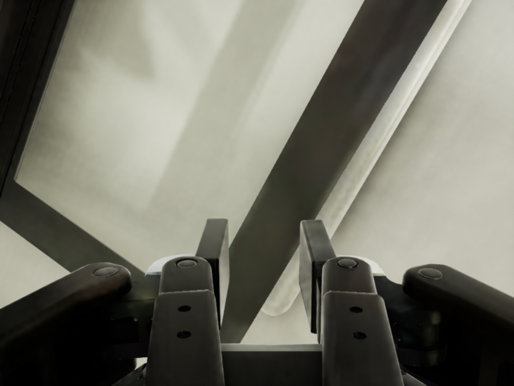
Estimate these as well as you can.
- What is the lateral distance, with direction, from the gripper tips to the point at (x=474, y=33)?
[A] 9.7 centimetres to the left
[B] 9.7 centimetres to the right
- [B] 9.7 centimetres to the right
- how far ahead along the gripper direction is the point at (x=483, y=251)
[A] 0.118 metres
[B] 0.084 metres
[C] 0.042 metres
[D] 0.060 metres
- [B] 0.084 metres
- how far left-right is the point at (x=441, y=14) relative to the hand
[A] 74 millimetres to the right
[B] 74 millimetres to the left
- [A] 74 millimetres to the right
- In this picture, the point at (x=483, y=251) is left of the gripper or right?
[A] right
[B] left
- [A] right
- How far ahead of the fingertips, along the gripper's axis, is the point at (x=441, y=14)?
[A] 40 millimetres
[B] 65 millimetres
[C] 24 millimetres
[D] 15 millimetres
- [B] 65 millimetres
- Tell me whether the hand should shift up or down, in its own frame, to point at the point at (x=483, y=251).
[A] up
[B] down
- [B] down
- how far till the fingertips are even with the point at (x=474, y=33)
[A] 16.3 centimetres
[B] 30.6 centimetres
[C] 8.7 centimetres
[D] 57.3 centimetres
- [C] 8.7 centimetres
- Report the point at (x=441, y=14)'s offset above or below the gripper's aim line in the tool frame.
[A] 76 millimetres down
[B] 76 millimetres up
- [B] 76 millimetres up
